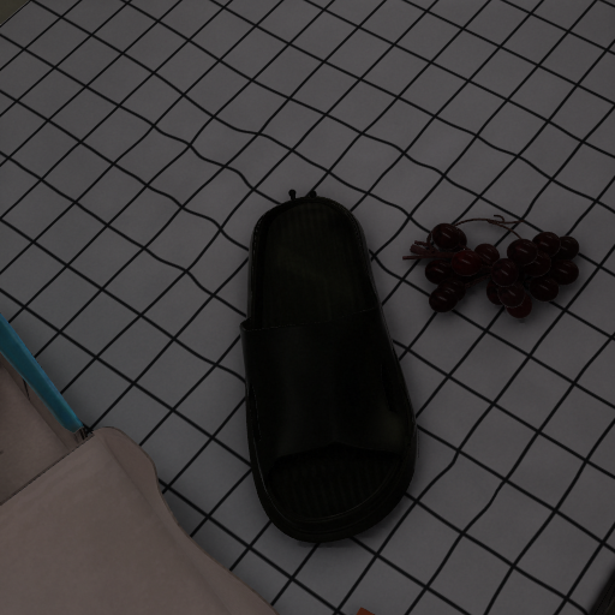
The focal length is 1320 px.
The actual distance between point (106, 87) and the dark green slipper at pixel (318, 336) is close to 36 centimeters.
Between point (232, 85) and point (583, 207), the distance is 31 centimeters.
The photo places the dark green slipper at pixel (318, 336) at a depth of 91 centimeters.
